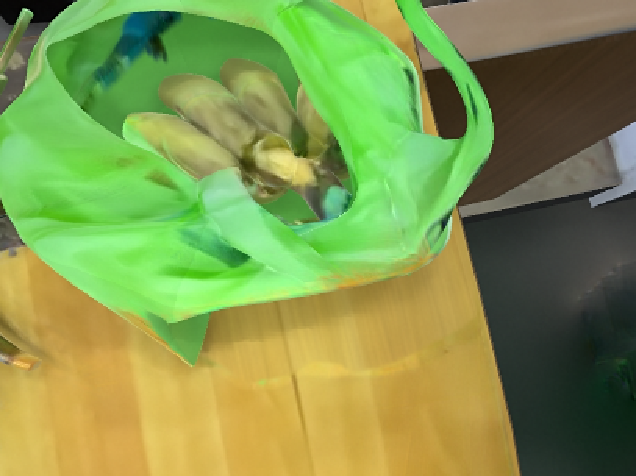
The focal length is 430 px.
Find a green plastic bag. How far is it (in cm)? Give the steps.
Location: (400, 181)
Edge pixels: (12, 222), (448, 38)
Size in pixels = √((448 - 12)² + (222 - 38)²) = 473 px
Actual size ≈ 23.3 cm
Distance from the camera = focal length × actual size / size in pixels = 430 × 23.3 / 473 = 21.2 cm
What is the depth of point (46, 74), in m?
0.221
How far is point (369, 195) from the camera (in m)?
0.233
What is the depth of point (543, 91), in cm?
46.7
